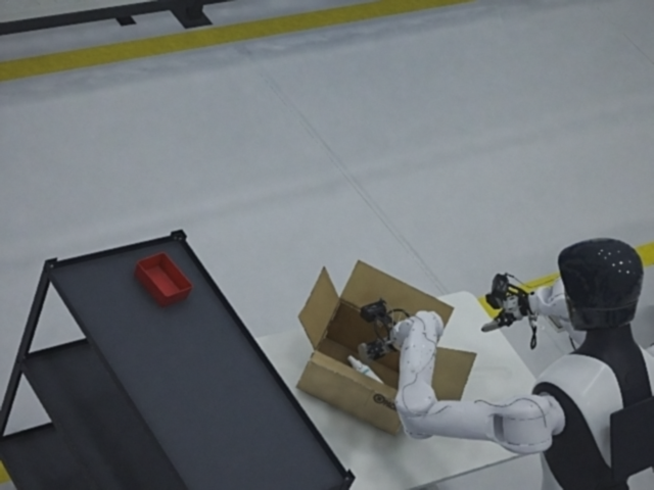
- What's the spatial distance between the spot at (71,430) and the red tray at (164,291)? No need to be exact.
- 0.4m.
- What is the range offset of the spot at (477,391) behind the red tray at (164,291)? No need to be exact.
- 0.8m.
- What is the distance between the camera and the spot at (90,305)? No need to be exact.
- 3.9m.
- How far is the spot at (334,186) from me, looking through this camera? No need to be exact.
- 6.1m.
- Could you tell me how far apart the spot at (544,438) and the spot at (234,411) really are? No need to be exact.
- 0.7m.
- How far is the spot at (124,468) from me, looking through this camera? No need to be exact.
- 4.0m.
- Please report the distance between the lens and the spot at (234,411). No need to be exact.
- 3.8m.
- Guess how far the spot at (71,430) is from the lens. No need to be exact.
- 4.0m.
